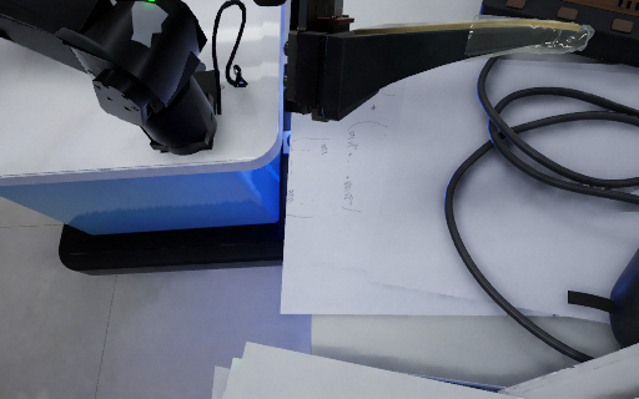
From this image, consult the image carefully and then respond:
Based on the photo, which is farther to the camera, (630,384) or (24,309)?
(24,309)

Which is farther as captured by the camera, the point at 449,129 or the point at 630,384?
the point at 449,129

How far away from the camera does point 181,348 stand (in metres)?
1.089

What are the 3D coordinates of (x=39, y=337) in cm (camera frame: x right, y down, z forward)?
(-76.4, 37.6, 116.4)

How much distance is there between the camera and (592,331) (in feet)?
0.992

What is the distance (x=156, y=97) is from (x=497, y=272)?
278mm

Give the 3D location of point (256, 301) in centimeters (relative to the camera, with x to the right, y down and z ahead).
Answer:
(-16.3, 26.2, 110.1)

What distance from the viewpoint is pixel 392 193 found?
0.359 meters

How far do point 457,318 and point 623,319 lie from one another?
106 millimetres

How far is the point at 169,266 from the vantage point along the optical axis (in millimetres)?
1062

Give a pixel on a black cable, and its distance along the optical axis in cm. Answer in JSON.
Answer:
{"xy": [598, 182], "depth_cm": 31.3}

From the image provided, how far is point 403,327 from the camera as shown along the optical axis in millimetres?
324

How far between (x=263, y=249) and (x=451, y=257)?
73.5cm

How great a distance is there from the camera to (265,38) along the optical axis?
1.452 feet

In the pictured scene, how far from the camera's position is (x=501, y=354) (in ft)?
1.005

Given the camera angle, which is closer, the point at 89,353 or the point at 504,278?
the point at 504,278

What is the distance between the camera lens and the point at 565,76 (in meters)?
0.370

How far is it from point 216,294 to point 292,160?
0.828 m
